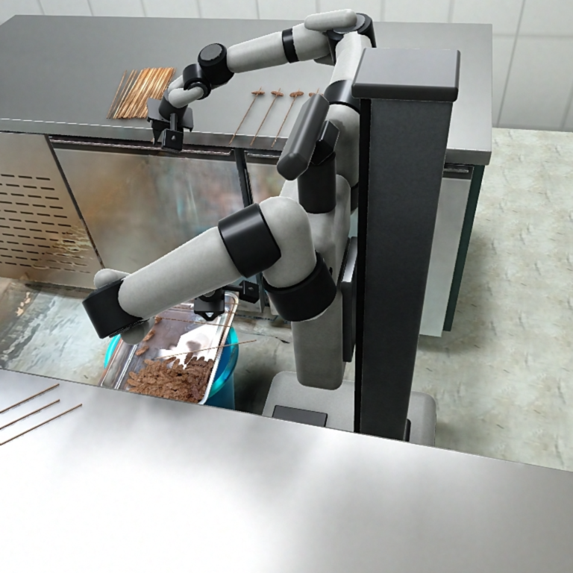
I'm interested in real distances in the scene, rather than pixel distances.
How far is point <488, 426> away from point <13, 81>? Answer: Looks like 1.81 m.
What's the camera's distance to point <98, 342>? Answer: Point <98, 342> sits about 2.03 m away.
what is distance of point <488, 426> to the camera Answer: The camera is 1.71 m from point <488, 426>.
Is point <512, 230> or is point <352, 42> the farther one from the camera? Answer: The farther one is point <512, 230>.
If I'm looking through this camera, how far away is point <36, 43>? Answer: That's 1.96 m.
